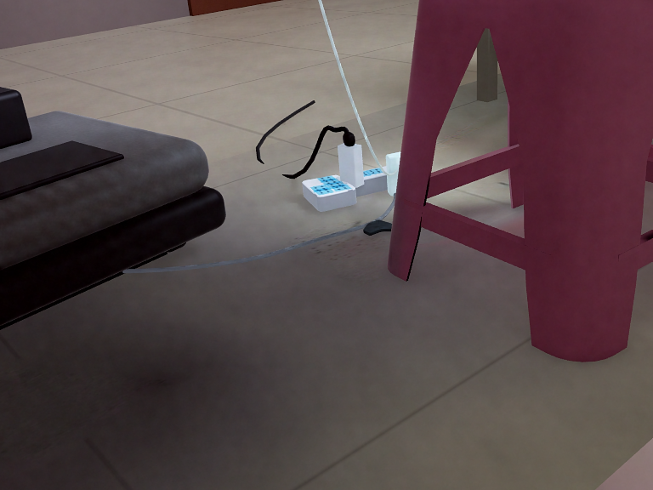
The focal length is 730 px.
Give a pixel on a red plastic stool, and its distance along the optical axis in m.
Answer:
(576,162), 0.781 m

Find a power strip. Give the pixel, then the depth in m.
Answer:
(315,190), 1.337 m

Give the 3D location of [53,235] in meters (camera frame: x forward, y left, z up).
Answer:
(0.981, 0.367, 0.013)

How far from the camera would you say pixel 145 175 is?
1.071 m

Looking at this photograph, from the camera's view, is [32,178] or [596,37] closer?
[596,37]

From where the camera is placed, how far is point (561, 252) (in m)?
0.816

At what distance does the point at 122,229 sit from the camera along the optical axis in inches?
41.84

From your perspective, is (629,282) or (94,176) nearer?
(629,282)

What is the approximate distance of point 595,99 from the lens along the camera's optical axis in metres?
0.758

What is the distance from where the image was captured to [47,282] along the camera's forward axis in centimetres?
98.2

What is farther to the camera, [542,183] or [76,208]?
[76,208]

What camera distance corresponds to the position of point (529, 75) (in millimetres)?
800

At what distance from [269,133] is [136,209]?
2.500 ft

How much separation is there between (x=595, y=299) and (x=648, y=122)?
0.665 feet

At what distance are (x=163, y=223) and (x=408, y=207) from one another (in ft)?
1.217

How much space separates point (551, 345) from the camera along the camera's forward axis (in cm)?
85.4

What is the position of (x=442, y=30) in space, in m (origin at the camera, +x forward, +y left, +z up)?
(0.893, -0.142, 0.263)

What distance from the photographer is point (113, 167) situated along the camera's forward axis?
105.3cm

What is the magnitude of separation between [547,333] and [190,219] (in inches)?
22.34
